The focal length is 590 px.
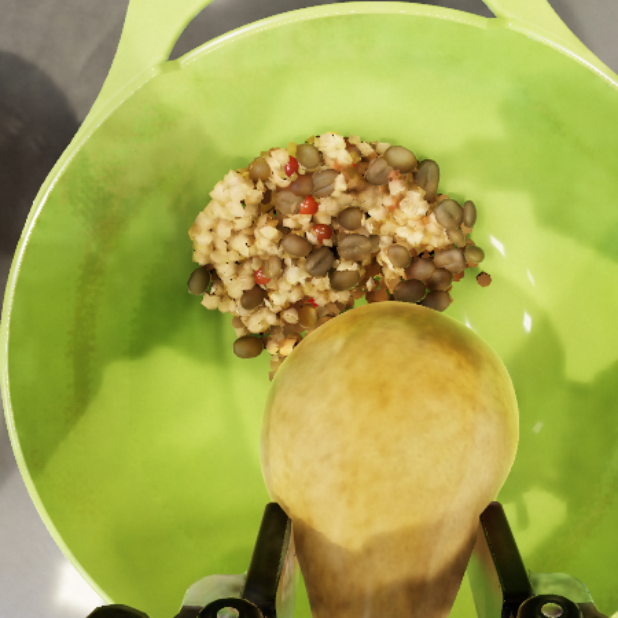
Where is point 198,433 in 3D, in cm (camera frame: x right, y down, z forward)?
(-4.0, 4.4, 20.4)

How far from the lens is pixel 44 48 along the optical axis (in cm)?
20.0

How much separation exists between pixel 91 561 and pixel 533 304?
16.4 cm

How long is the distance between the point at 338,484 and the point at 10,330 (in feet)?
0.28

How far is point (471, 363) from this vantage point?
13.6 centimetres

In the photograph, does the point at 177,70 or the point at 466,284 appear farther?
the point at 466,284

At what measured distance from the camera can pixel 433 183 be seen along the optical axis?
18.1cm

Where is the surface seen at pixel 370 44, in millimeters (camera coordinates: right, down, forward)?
(14, -66, 137)

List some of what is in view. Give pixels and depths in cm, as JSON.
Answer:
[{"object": "food scraps", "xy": [317, 256], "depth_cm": 18.8}, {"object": "yellow pear", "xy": [375, 385], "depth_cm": 12.8}]

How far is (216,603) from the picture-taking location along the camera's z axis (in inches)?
3.75

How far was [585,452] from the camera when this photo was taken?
18.1 centimetres

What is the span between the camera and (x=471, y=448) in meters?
0.12

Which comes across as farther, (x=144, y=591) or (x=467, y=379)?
(x=144, y=591)

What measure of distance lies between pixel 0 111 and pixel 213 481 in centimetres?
16.6

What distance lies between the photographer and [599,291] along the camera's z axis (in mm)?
175

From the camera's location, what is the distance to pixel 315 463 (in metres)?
0.12

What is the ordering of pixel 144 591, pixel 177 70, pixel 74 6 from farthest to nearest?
pixel 74 6 > pixel 144 591 > pixel 177 70

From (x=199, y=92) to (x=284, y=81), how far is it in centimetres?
2.6
